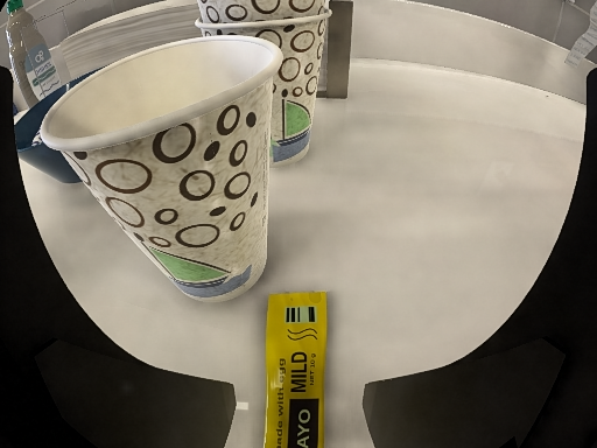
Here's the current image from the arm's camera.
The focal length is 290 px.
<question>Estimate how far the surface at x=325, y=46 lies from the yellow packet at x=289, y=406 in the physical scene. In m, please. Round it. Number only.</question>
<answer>0.30</answer>
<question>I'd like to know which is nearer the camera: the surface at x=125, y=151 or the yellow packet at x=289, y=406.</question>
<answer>surface at x=125, y=151</answer>
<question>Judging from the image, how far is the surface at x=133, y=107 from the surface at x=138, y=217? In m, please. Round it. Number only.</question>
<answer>0.07</answer>
